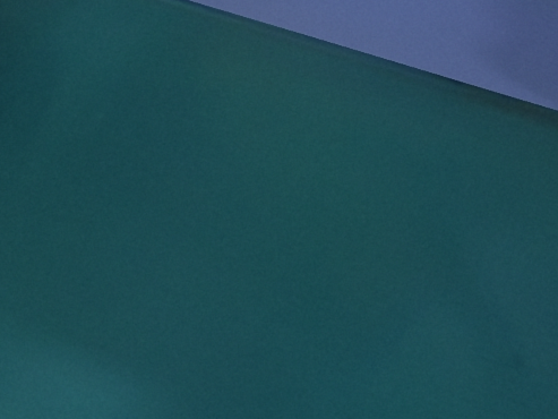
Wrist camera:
In terms of distance from the camera, does the point at (375, 171) exceed the point at (415, 391)? Answer yes or no.
=> Yes.
How far does the camera sit from the point at (557, 298) in inches? Round it. Number only.
=> 13
Estimate how far the point at (375, 171) lies from the point at (342, 375) in the physical scene. Answer in inches. Round it. Number only.
=> 4
Given the point at (125, 46) and the point at (157, 415), return the one closer to the camera.
=> point at (157, 415)
How far does the camera sit from the point at (342, 375) in inches? Round it. Number only.
=> 13
